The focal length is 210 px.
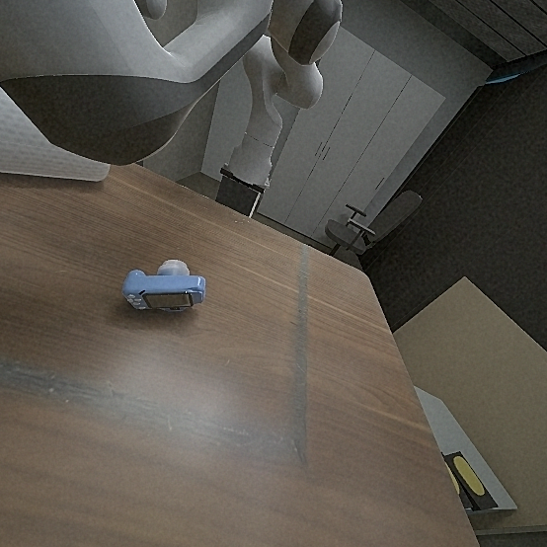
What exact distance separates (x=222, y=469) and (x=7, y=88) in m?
0.303

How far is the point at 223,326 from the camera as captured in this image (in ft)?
0.969

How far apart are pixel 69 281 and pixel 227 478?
26.6cm

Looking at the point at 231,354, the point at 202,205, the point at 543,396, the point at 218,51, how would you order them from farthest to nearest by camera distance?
the point at 543,396, the point at 202,205, the point at 231,354, the point at 218,51

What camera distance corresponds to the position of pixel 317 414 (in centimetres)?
26.3

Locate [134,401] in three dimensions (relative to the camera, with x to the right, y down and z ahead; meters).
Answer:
(-0.125, 0.114, 0.204)

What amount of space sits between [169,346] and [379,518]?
27.3cm

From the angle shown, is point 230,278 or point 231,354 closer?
point 231,354

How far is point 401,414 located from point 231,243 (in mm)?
409

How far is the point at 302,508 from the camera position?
0.199 meters

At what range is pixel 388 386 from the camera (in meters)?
0.339

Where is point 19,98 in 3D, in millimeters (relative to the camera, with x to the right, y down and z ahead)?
(-144, -101, 117)

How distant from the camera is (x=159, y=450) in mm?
189

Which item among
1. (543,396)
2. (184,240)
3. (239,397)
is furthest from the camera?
(543,396)

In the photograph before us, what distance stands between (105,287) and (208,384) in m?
0.173

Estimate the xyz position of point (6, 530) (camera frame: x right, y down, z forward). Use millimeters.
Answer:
(-156, 149, 142)

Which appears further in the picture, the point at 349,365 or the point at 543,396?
the point at 543,396

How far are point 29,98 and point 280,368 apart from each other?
31.7 centimetres

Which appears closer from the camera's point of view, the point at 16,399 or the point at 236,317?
the point at 16,399

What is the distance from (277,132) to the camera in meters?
0.665

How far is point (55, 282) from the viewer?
247 mm

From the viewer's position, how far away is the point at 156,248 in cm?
34.6

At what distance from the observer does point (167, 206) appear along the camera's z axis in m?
0.443
